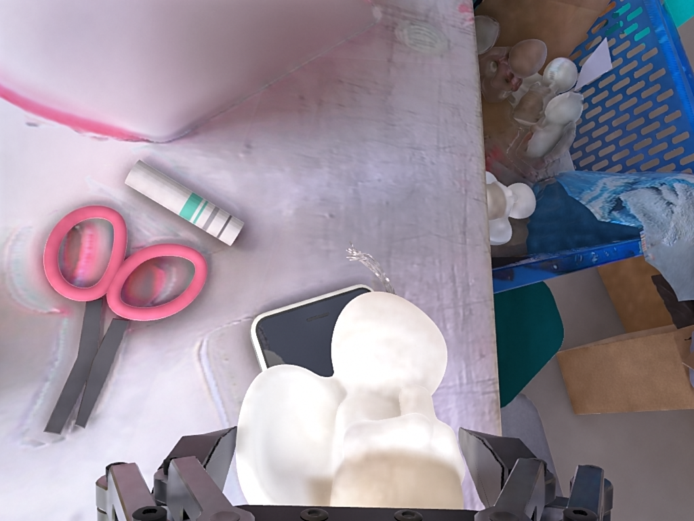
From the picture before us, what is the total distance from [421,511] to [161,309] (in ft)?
0.74

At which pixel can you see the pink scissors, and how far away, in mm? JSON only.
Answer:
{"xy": [85, 368], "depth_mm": 313}

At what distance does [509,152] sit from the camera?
2.866ft

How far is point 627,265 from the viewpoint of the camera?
1.39 metres

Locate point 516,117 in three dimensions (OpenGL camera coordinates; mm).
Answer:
(238, 200, -883)

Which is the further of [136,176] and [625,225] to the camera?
[625,225]

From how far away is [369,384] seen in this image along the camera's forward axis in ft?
0.76

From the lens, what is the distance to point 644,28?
801 millimetres

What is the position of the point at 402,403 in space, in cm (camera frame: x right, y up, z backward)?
(2.0, -5.0, -22.1)

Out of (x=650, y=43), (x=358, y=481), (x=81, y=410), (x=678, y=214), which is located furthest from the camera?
(x=650, y=43)

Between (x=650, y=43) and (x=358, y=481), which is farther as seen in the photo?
(x=650, y=43)

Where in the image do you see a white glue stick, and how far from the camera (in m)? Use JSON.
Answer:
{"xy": [208, 219], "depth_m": 0.346}

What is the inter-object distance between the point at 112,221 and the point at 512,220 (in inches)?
24.34

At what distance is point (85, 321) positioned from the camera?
12.52 inches

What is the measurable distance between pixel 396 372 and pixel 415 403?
1.4 cm

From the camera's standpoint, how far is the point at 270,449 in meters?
0.23

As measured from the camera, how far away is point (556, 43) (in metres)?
0.87

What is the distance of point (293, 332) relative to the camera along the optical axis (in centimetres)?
35.0

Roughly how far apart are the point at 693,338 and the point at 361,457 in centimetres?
106.2

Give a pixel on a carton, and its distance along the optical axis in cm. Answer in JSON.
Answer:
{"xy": [654, 384], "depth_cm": 114.0}
